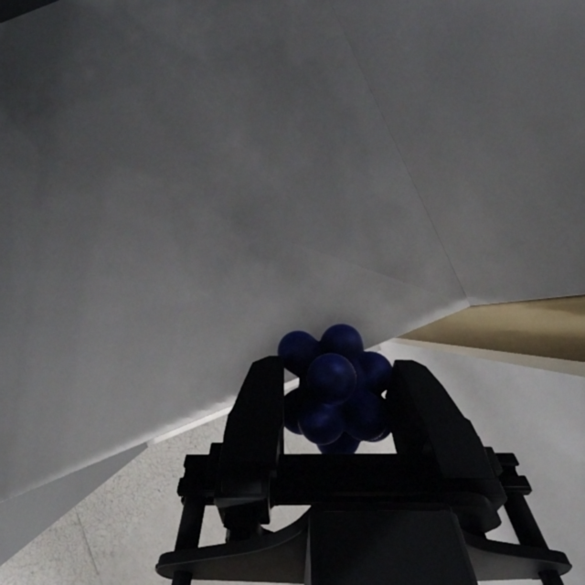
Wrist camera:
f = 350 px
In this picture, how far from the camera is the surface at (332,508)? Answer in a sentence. By my estimate, the surface at (332,508) is 6.6 centimetres from the camera.
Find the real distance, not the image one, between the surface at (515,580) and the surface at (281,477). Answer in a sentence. Measured in 3D, the distance from the surface at (515,580) to the surface at (281,477) is 22.1 centimetres.
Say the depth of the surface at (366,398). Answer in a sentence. The distance from the camera to the surface at (366,398) is 12.3 centimetres.
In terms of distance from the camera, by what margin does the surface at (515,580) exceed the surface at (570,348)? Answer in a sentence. Compared with the surface at (570,348), the surface at (515,580) is farther from the lens by 9.5 centimetres.
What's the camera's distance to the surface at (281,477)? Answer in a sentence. The estimated depth of the surface at (281,477) from the camera is 10.0 centimetres.
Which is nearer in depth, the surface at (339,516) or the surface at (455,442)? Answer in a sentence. Comparing the surface at (339,516) with the surface at (455,442), the nearer to the camera is the surface at (339,516).
